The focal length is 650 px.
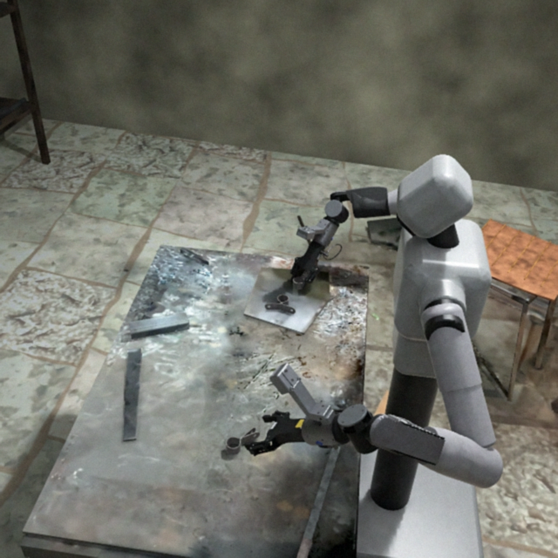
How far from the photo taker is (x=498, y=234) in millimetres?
2971

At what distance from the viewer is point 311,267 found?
2.08m

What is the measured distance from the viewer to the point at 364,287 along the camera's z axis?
215.8 centimetres

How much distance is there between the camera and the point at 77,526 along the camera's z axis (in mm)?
1453

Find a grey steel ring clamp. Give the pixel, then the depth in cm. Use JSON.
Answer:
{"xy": [245, 438], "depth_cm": 163.3}

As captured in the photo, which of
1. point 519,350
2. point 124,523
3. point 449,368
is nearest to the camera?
point 449,368

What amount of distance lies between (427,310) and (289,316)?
695 millimetres

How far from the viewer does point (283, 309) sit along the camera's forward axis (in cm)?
203.6

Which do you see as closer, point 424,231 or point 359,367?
point 424,231

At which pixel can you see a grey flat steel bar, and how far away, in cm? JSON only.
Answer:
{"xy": [331, 459], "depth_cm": 160.6}

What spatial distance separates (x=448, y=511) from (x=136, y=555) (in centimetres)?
111.0

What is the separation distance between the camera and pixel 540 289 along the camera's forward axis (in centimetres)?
266.5

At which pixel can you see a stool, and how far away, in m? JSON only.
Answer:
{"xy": [524, 250], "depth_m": 2.873}

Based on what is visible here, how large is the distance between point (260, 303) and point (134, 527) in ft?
2.67

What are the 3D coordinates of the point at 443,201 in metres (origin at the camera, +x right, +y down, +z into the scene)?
(0.344, -0.162, 1.367)

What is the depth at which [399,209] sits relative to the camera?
1.42m

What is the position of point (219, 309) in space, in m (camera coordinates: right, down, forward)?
(-0.188, 0.095, 2.050)

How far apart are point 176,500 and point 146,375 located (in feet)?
1.36

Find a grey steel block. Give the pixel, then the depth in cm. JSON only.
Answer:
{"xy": [171, 323], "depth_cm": 193.5}

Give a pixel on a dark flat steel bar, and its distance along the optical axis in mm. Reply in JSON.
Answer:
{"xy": [131, 392], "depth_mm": 1756}

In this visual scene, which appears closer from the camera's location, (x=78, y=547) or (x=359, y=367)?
(x=78, y=547)

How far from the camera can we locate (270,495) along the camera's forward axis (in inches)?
60.18
